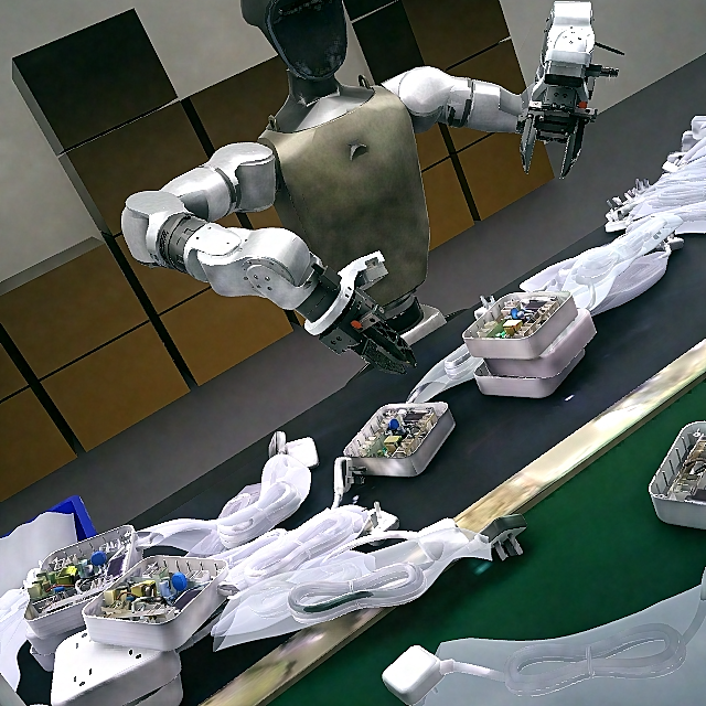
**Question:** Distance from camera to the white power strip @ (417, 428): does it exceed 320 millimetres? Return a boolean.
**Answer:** True

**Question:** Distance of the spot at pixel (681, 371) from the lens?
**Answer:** About 735 millimetres

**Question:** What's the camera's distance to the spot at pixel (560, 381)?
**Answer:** About 809 millimetres

